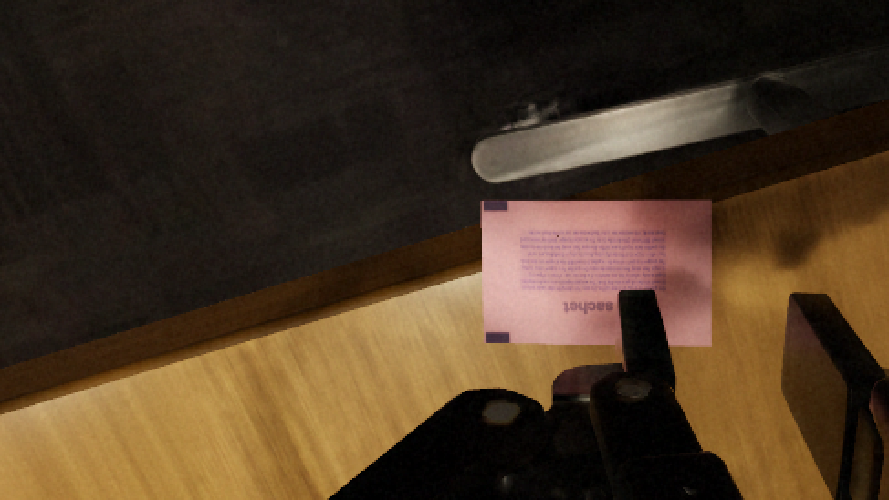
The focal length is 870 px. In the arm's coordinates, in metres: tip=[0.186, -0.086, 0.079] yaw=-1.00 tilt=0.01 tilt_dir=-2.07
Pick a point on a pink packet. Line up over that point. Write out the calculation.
Pink packet: at (590, 249)
Where the gripper would land: (694, 269)
Error right in the picture ~ -0.024 m
Error up in the picture ~ 0.005 m
Picture right, in the arm's axes = (cos(yaw), sin(yaw)) = (cos(-1.00), sin(-1.00)) = (0.540, -0.841)
Picture up, in the arm's axes = (-sin(yaw), cos(yaw)) = (0.841, 0.540)
Move = error right * picture right + error up * picture up = -0.024 * (0.540, -0.841) + 0.005 * (0.841, 0.540) = (-0.009, 0.023) m
New position = tip + move = (0.186, -0.086) + (-0.009, 0.023) = (0.177, -0.063) m
Length of the move = sqrt((-0.009)**2 + 0.023**2) = 0.025 m
Lined up already (within 0.02 m)? 0.025 >= 0.02, so no
